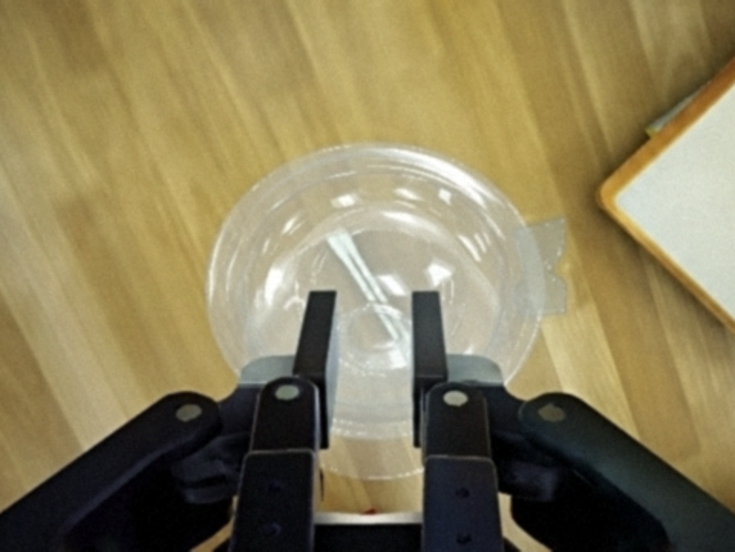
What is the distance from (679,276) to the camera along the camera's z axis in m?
0.29

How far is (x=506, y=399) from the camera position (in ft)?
0.47

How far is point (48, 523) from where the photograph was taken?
0.11 metres

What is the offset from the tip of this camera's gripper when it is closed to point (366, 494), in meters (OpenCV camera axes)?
(-0.002, 0.094, 0.165)

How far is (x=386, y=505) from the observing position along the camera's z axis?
1.148 ft

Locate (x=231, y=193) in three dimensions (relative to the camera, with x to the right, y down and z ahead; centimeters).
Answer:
(-6.1, -3.7, 31.8)

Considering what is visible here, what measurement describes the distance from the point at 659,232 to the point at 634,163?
3.0cm

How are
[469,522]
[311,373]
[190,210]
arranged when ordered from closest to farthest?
1. [469,522]
2. [311,373]
3. [190,210]

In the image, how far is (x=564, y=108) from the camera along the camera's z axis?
305mm

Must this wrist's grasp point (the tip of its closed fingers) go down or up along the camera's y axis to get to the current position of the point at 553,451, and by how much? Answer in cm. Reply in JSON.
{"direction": "down", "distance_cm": 1.8}

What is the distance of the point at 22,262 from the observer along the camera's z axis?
1.078 ft

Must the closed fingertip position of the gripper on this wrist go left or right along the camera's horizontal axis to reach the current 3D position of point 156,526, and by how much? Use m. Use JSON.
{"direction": "left", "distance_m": 0.043}

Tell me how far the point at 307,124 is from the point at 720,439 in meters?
0.25

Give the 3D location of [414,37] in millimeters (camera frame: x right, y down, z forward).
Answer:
(20, -102, 301)

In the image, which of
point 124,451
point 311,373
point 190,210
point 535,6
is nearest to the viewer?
point 124,451

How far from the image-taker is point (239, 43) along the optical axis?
304 mm

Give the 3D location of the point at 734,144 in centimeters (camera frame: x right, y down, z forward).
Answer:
(14.5, -5.2, 27.4)

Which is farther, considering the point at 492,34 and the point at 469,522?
the point at 492,34

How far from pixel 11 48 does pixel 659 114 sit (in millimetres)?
283

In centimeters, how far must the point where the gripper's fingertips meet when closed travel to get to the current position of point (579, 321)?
17.2

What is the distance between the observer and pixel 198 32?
30.3 centimetres

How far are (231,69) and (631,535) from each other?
25.3 centimetres

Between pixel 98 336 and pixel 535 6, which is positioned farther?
pixel 98 336

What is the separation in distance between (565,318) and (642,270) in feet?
0.13

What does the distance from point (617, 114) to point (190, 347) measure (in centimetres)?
22.2

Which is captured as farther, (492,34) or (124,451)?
(492,34)

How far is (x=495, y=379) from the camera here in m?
0.15
